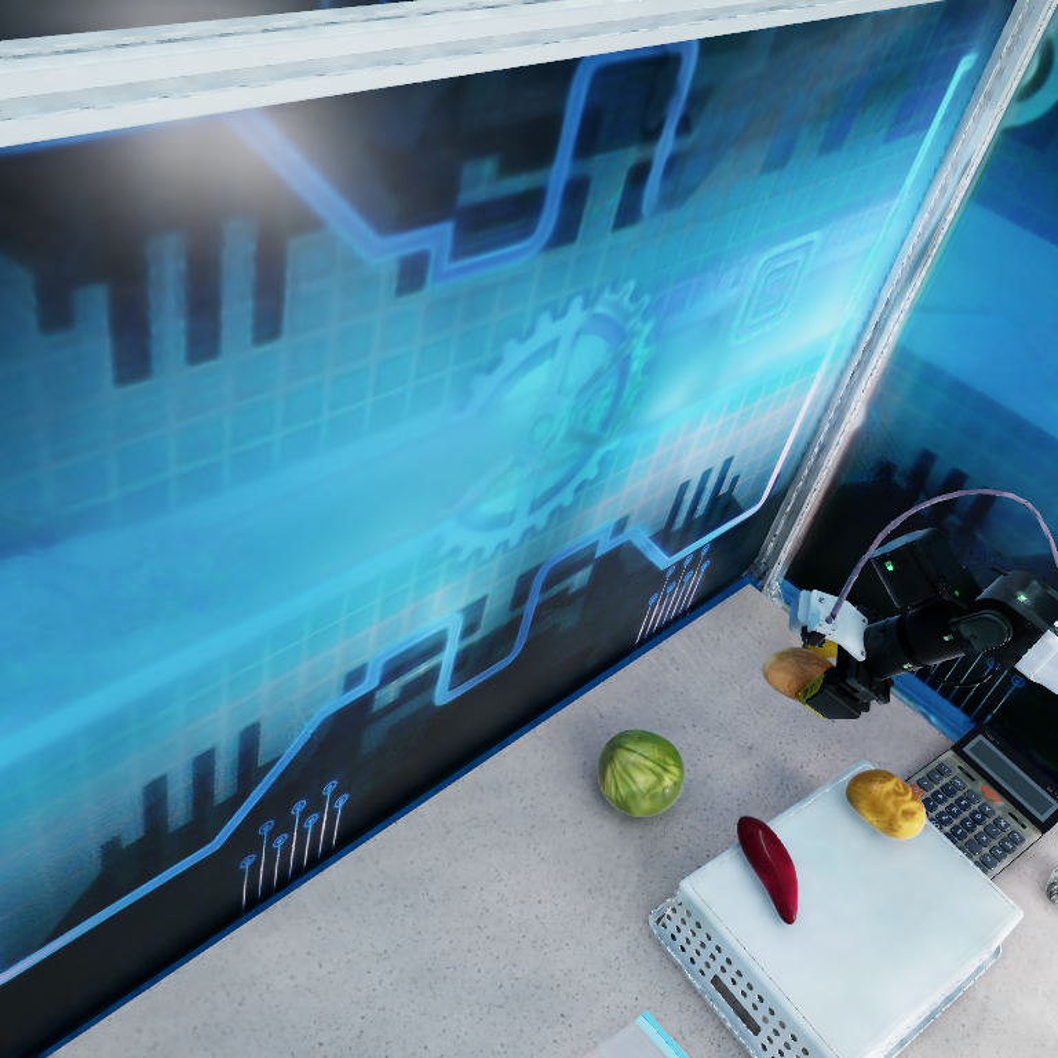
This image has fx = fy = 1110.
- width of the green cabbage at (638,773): 98 millimetres
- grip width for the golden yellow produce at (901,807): 60 millimetres
